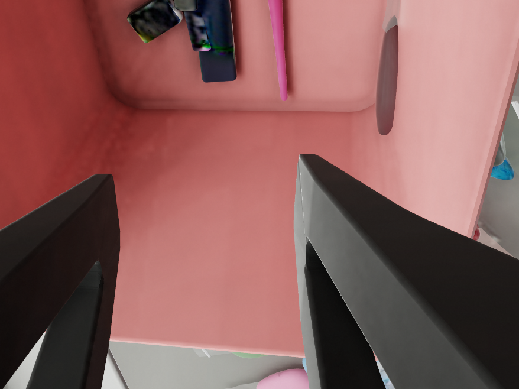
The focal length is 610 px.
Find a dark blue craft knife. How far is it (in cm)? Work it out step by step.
Location: (216, 55)
Opposite edges: (128, 14), (230, 5)
Size in pixels = sqrt((230 - 128)**2 + (14 - 5)**2) = 102 px
Physical size ~ 3.9 cm
Depth = focal length * physical size / size in pixels = 610 * 3.9 / 102 = 23.3 cm
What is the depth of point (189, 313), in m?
0.199
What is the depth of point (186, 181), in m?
0.236
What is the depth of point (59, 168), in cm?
22.9
